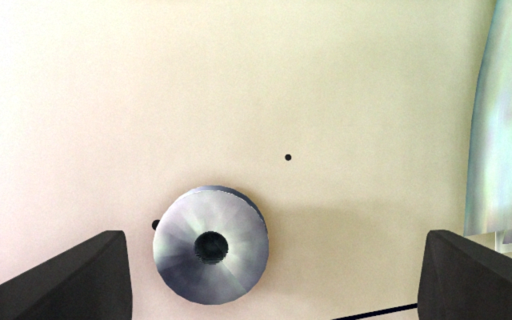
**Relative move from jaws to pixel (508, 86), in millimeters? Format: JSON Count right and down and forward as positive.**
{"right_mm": 42, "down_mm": -17, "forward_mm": 30}

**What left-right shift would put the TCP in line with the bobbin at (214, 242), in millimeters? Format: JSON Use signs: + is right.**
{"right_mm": -11}

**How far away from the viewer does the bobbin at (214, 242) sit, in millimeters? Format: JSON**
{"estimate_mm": 112}

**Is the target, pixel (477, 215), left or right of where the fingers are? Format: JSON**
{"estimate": "right"}

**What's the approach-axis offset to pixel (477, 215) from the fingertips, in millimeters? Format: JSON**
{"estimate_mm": 22}

